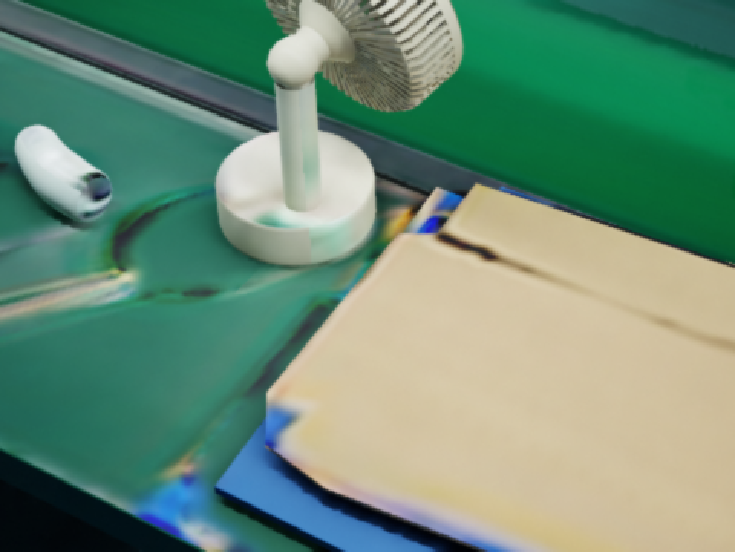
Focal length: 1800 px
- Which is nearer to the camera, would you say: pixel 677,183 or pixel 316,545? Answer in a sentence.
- Of pixel 316,545 and pixel 677,183, the one nearer the lens is pixel 316,545.
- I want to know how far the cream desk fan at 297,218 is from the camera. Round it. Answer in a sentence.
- Measured from the camera, the cream desk fan at 297,218 is 119cm away.
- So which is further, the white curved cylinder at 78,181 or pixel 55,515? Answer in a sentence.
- Of the white curved cylinder at 78,181 and pixel 55,515, the more distant from the viewpoint is pixel 55,515.
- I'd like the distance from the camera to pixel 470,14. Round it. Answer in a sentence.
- Along the camera's viewing axis, pixel 470,14 is 143cm out.
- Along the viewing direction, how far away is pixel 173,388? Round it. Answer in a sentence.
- From the viewpoint of this photo, pixel 173,388 is 113cm away.
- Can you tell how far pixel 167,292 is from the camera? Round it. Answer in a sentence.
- Looking through the camera, pixel 167,292 is about 120cm away.
